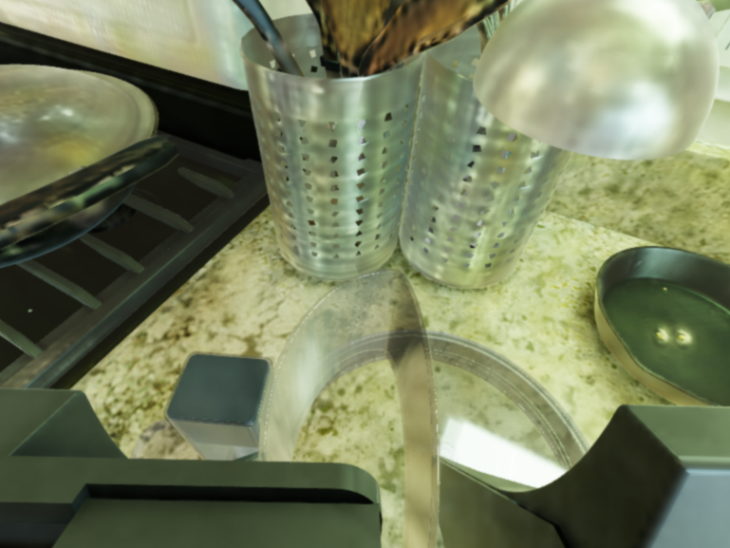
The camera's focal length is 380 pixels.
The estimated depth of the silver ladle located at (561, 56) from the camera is 0.120m.
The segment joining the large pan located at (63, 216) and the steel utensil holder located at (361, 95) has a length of 0.182m.
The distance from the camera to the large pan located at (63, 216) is 0.210m.
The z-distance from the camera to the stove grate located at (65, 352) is 0.268m.
